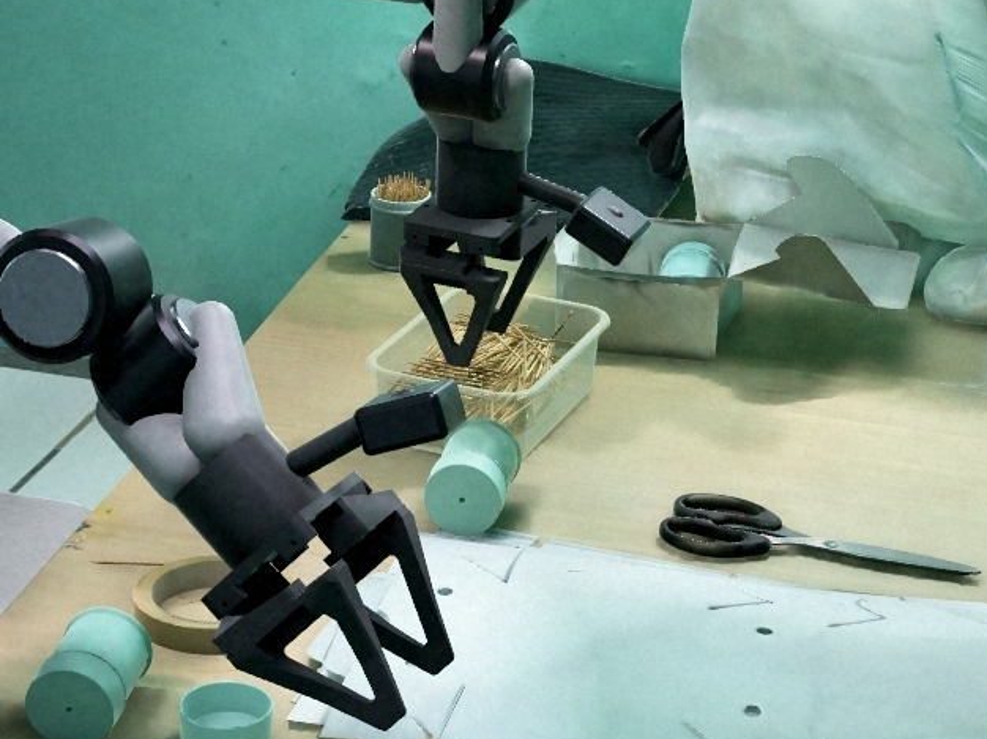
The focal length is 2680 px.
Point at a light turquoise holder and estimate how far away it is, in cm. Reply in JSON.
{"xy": [87, 659], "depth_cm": 138.0}
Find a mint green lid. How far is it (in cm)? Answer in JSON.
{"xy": [219, 731], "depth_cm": 137.7}
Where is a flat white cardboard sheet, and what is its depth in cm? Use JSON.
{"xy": [905, 672], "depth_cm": 145.8}
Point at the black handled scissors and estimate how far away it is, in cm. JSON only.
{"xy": [700, 519], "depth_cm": 164.9}
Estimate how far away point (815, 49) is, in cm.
193.4
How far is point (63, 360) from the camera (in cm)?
124.7
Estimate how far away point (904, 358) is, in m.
1.927
